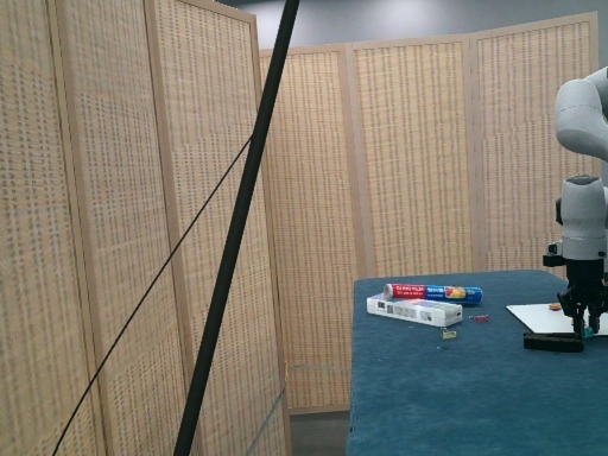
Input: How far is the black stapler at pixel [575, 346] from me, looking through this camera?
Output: approximately 114 cm
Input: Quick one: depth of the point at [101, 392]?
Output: approximately 109 cm
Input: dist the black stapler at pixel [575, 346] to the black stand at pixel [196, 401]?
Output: approximately 81 cm
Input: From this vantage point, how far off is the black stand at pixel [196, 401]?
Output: approximately 75 cm
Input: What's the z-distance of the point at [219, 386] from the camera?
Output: approximately 171 cm
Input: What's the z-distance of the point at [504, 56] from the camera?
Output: approximately 236 cm
